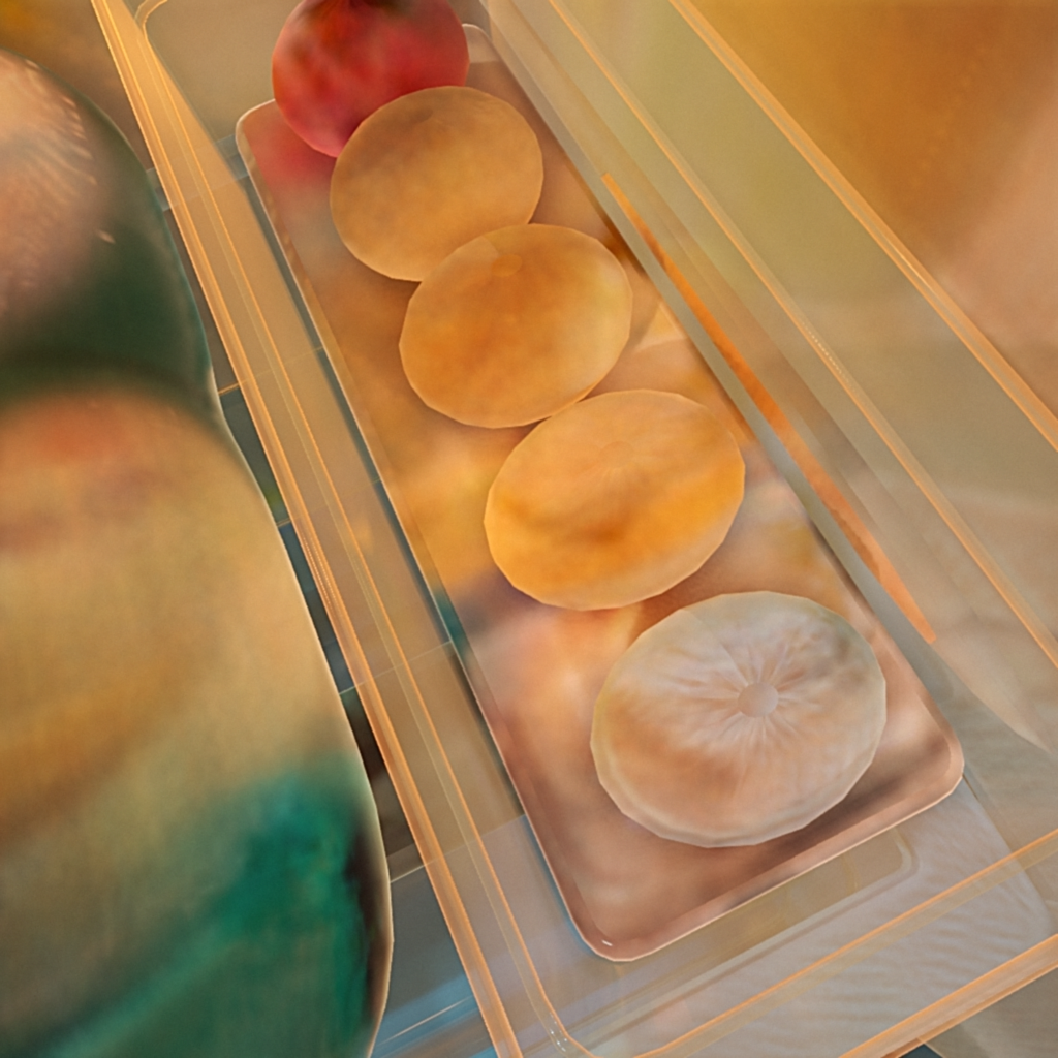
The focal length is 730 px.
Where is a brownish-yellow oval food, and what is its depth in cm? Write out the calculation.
Pixel: (484, 157)
Edge pixels: (337, 229), (527, 125)
Size in pixels = sqrt((527 - 337)^2 + (229 - 125)^2) = 217 px
Physical size ≈ 5.2 cm
Distance = focal length * physical size / size in pixels = 730 * 5.2 / 217 = 17.5 cm
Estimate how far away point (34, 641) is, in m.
0.115
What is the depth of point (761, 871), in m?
0.144
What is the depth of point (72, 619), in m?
0.118
